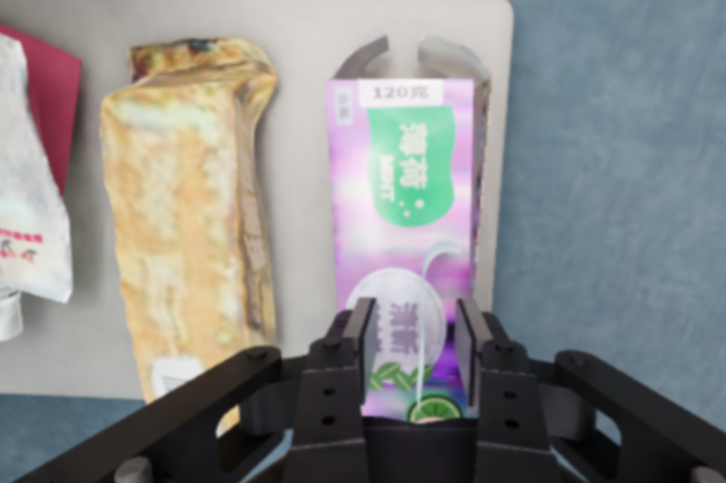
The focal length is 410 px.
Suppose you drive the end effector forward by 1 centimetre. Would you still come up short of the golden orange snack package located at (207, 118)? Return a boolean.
True

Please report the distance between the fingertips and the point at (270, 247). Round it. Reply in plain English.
Straight-line range from the fingertips to the point at (270, 247): 10 centimetres.

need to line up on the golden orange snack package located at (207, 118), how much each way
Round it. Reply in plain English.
To face the golden orange snack package located at (207, 118) head-on, the hand should translate 8 centimetres left and 8 centimetres up.

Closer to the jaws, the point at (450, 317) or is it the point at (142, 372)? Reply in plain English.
From the fingertips, the nearer of the point at (450, 317) and the point at (142, 372) is the point at (450, 317).

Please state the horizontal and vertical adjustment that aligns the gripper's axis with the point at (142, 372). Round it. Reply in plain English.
The alignment correction needed for the point at (142, 372) in the tool frame is 12 centimetres left and 3 centimetres down.

